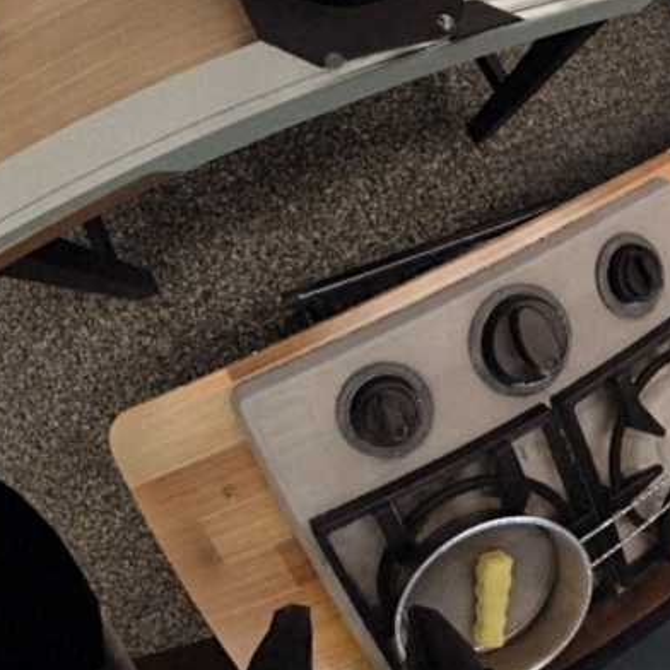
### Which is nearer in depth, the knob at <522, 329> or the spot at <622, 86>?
The knob at <522, 329> is closer.

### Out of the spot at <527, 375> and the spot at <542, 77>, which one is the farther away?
That would be the spot at <542, 77>.

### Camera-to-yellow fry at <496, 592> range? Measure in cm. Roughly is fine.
Close to 23 centimeters.

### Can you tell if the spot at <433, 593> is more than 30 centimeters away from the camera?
No.

